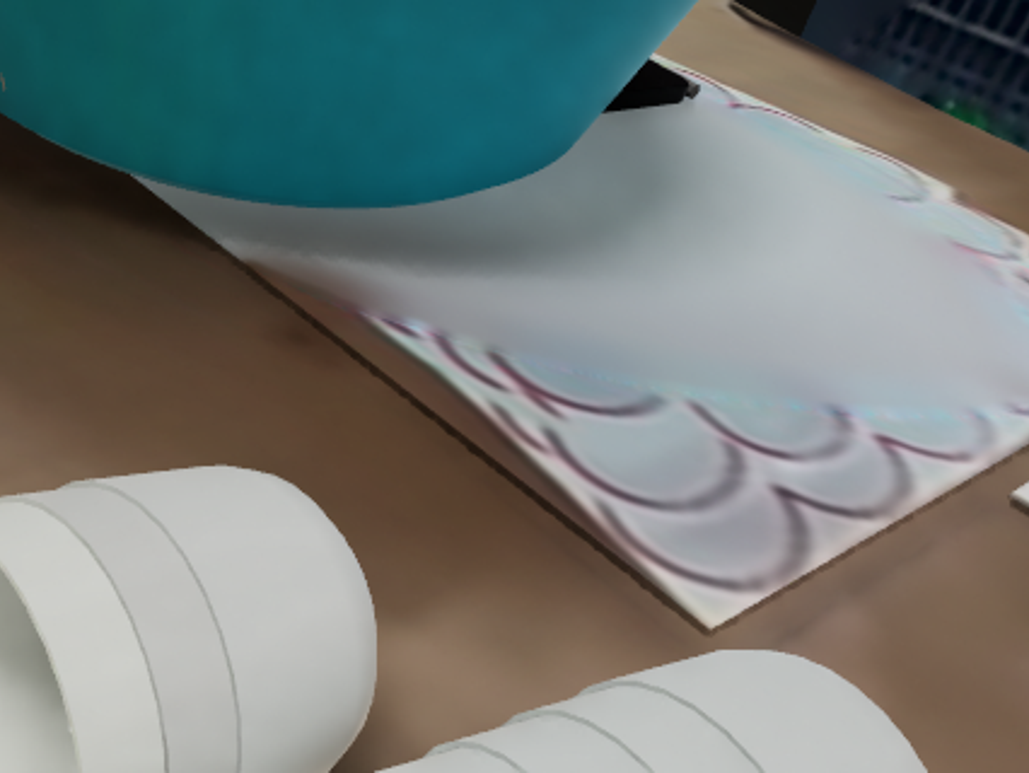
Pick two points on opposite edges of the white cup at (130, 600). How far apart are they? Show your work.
Actual size ≈ 3.4 cm
Opposite edges: (57, 490), (236, 758)
Size in the image = sqrt((236 - 57)^2 + (758 - 490)^2) = 322 px
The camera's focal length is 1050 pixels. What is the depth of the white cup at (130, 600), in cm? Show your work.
Depth = focal length * actual size / size in the image = 1050 * 3.4 / 322 = 11.1 cm
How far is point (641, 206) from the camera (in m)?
0.314
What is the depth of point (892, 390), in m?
0.260
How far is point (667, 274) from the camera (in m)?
0.282
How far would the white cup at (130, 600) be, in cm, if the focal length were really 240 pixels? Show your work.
Depth = focal length * actual size / size in the image = 240 * 3.4 / 322 = 2.5 cm
